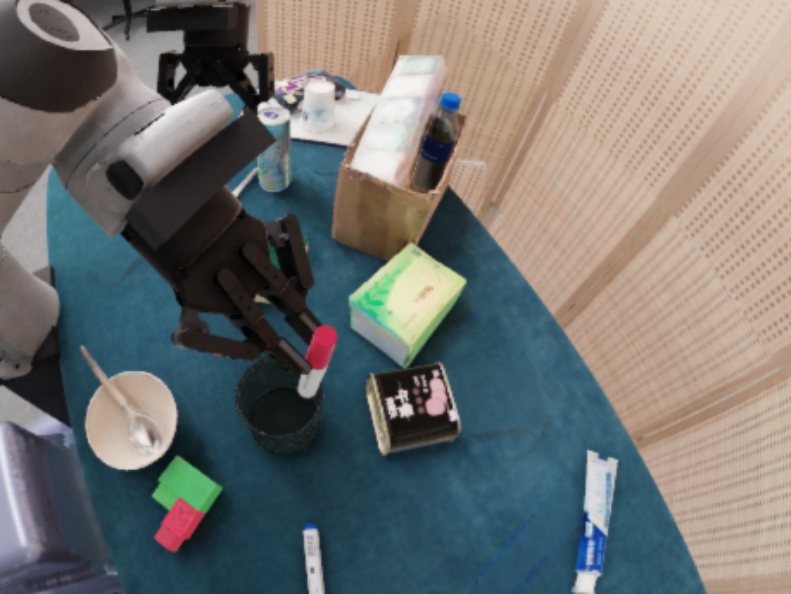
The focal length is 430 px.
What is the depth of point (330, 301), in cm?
58.8
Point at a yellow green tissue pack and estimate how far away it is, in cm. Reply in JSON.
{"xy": [392, 318], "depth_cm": 52.1}
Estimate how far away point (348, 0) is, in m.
1.022
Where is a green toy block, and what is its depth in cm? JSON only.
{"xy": [206, 491], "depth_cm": 43.4}
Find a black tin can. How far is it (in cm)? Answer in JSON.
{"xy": [429, 408], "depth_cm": 47.8}
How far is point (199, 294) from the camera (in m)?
0.266
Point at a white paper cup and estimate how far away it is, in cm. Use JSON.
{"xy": [315, 106], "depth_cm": 68.3}
